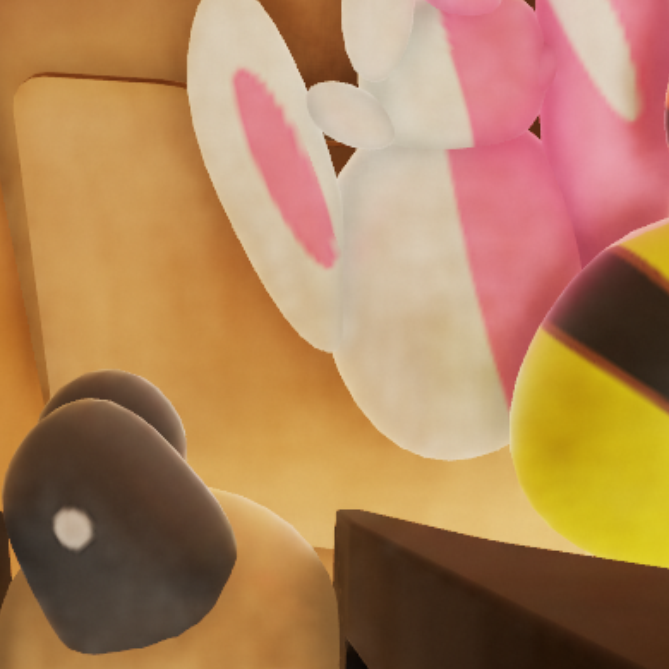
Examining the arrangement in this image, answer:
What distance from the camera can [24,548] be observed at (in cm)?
7.7

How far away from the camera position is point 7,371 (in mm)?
157

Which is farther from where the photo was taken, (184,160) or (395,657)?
(184,160)

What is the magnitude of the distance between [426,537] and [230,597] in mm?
23

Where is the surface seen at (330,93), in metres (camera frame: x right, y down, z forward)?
(-0.001, -0.026, 0.110)

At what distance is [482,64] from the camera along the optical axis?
4.23 inches

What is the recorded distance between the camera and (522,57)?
10.9 centimetres

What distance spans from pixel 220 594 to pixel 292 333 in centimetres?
7.9

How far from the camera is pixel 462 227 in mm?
111

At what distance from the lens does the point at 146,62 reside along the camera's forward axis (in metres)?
0.134

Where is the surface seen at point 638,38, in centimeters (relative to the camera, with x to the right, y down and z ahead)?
(3.1, -3.0, 10.8)

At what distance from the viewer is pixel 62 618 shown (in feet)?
0.251

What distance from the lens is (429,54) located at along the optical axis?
108 mm

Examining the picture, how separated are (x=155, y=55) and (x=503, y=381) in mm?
63

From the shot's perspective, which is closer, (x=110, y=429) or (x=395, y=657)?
(x=395, y=657)

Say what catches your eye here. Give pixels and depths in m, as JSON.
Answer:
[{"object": "tan animal figurine", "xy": [191, 661], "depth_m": 0.076}]

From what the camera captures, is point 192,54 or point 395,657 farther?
point 192,54
